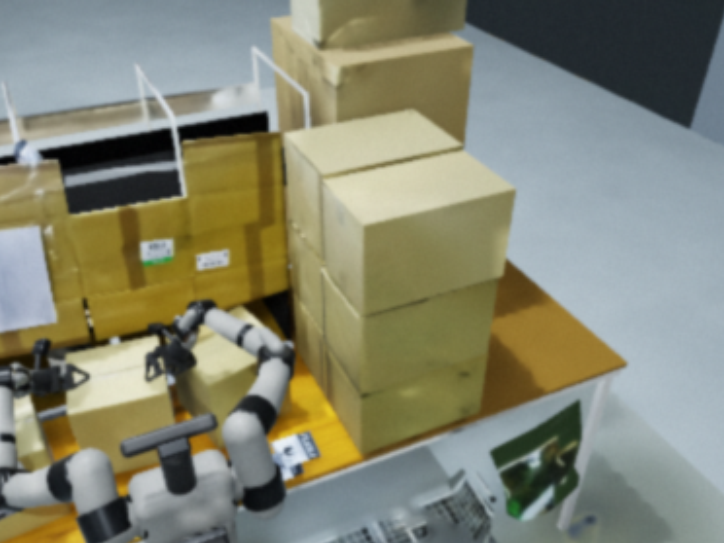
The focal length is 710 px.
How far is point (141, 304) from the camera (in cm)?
201.6
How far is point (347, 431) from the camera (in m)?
2.079
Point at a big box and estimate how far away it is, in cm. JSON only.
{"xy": [339, 154], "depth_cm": 179.7}
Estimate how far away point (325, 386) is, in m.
2.170
